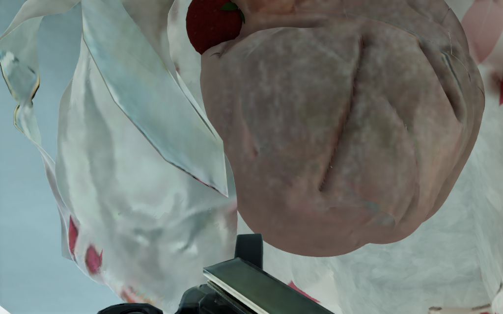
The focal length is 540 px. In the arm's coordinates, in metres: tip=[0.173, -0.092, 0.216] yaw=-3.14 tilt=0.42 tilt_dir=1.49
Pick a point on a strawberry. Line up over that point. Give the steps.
Strawberry: at (220, 26)
Where the gripper would land: (339, 39)
Offset right in the picture ≈ -0.066 m
Offset up in the picture ≈ -0.007 m (measured in the arm's xy plane; from this camera angle, the point appears above the landing spot)
Picture right, in the arm's axes = (cos(yaw), sin(yaw)) = (cos(-3.14), sin(-3.14)) = (-1.000, -0.002)
Picture up, in the arm's axes = (-sin(yaw), cos(yaw)) = (0.002, -1.000)
Move = offset right × picture right + offset up × picture up = -0.066 × (-1.000, -0.002) + (-0.007) × (0.002, -1.000) = (0.066, 0.007) m
New position = tip + move = (0.173, -0.092) + (0.066, 0.007) = (0.239, -0.085) m
Length of the move = √(0.066² + 0.007²) = 0.066 m
Lined up before the move (within 0.02 m)? 0.066 ≥ 0.02, so no
